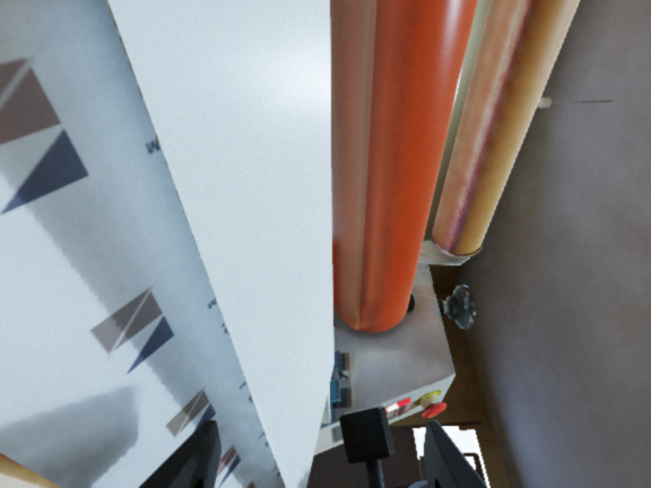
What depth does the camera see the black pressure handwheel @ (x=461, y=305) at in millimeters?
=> 614
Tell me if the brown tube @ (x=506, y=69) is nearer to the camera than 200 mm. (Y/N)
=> N
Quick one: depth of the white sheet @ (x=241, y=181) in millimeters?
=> 89
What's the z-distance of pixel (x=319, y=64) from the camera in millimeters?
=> 141
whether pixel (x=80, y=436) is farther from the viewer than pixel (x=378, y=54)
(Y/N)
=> N
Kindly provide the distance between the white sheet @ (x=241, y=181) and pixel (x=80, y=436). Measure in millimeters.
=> 81
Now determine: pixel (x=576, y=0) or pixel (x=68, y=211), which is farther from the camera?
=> pixel (x=576, y=0)
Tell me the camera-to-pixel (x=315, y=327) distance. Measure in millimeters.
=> 222
